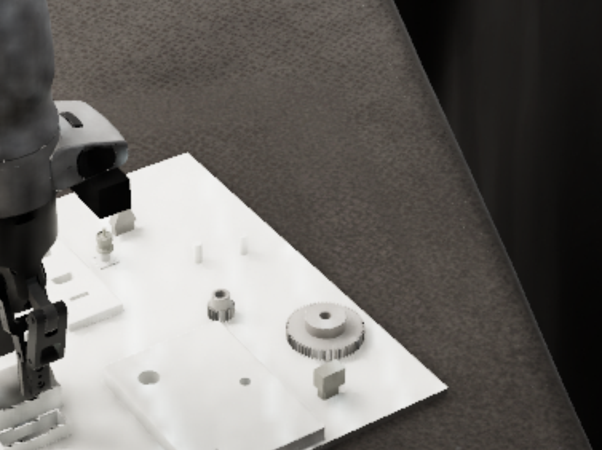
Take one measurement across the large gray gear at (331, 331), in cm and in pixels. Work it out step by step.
Actual size ≈ 6.1 cm
Edge pixels: (285, 331), (364, 331)
Size in the image = 364 - 285 = 79 px
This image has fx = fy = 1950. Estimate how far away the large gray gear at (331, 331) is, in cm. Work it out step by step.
Distance from the camera = focal length × actual size / size in the image = 1950 × 6.1 / 79 = 150.6 cm
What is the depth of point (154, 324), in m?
1.545
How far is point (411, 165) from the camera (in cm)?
174.2
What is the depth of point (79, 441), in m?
1.434
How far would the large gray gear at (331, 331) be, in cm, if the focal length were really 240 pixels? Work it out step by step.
Distance from the camera = focal length × actual size / size in the image = 240 × 6.1 / 79 = 18.5 cm
